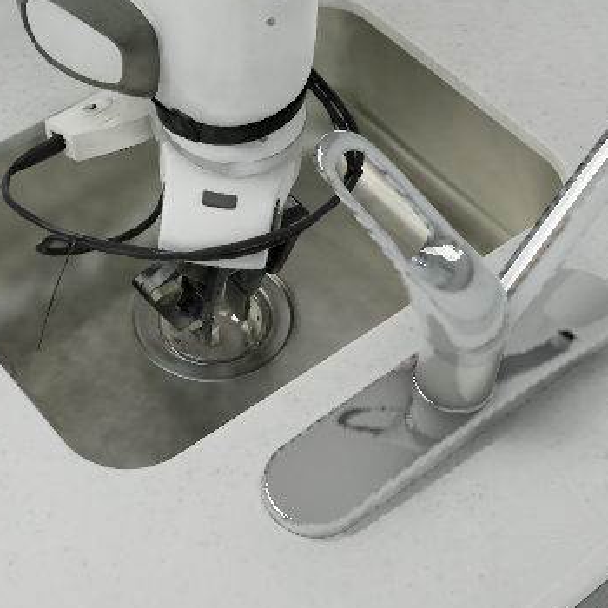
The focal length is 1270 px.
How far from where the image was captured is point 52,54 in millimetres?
724

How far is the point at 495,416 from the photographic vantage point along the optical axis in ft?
2.305

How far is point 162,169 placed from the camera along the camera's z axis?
76.1 cm

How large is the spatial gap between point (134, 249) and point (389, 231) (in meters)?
0.336

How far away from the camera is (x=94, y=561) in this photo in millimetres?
644

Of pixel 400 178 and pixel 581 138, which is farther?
pixel 581 138

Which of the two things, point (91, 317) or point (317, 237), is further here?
point (317, 237)

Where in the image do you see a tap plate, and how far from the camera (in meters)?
(563, 323), 0.739 meters

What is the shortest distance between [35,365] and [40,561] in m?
0.280

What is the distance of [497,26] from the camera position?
92.8 centimetres

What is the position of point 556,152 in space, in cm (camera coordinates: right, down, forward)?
(16.7, -10.1, 84.9)

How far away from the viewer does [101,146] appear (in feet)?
2.615

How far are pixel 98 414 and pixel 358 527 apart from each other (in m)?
0.277

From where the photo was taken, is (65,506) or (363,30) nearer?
(65,506)

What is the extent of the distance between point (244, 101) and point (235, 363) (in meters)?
0.273

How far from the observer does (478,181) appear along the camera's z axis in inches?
37.28

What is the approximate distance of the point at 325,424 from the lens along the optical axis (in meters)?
0.687

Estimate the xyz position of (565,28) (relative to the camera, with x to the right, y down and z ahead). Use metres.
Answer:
(0.189, -0.200, 0.930)

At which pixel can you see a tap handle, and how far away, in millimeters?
[456, 275], 640 millimeters
